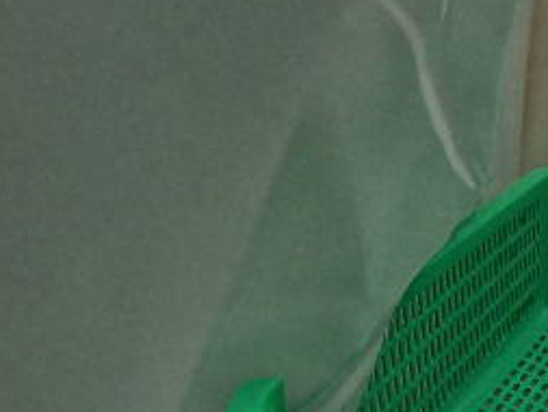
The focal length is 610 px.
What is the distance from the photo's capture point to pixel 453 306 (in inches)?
13.35

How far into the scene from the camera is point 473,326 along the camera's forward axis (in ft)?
1.179

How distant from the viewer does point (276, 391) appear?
240 mm

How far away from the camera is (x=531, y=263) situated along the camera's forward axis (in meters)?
0.412

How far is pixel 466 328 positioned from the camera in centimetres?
35.4

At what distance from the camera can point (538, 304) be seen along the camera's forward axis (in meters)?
0.429

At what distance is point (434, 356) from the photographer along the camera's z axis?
330mm

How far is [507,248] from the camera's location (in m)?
0.382
